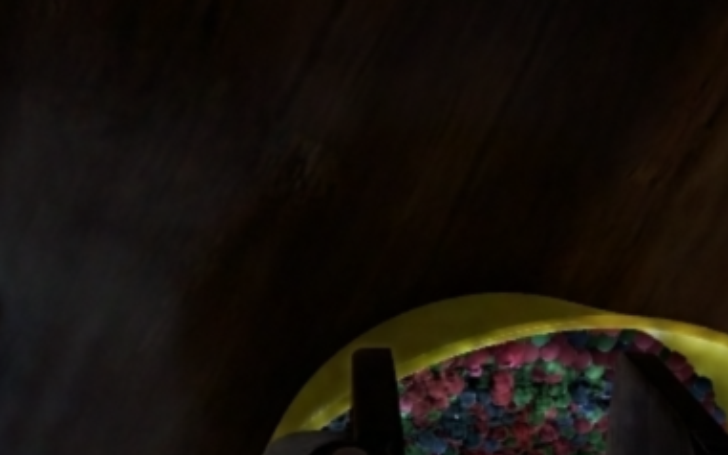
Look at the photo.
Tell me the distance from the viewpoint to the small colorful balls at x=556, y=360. It's about 0.242 metres away.
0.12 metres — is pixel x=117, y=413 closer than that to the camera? No.
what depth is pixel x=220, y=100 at Somewhere near 0.235 metres.
